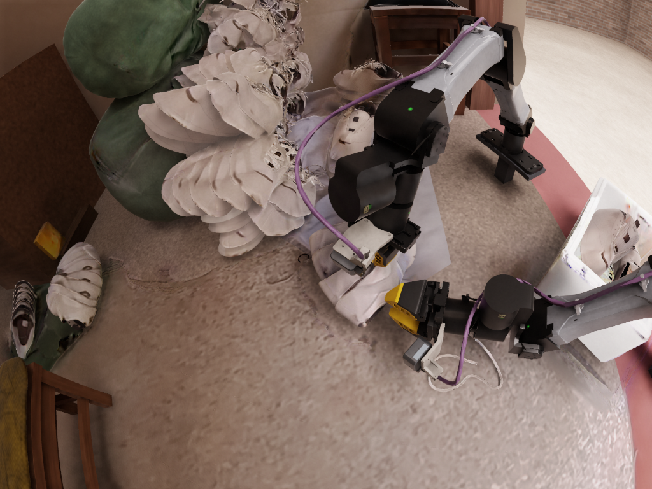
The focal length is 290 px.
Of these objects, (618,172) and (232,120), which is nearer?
(232,120)

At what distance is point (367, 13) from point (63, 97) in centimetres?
148.7

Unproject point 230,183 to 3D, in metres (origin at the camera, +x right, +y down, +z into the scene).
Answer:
(-0.189, -0.121, 0.534)

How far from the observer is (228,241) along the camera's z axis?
638 mm

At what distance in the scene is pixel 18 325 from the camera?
65.5 centimetres

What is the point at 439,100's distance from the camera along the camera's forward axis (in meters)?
0.271

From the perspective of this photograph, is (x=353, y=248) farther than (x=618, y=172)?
No

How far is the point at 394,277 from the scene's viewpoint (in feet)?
1.703

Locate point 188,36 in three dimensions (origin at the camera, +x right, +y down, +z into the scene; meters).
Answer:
(-0.385, -0.584, 0.589)

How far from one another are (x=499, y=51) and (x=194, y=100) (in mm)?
520

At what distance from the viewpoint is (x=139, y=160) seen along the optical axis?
630mm

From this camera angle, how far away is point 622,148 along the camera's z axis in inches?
36.68

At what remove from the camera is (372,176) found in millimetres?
298

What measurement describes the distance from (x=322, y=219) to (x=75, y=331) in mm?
961

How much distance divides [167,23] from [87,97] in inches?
41.95

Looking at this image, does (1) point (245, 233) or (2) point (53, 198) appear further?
(2) point (53, 198)

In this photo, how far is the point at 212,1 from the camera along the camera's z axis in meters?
0.601

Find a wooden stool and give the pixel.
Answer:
(436, 18)
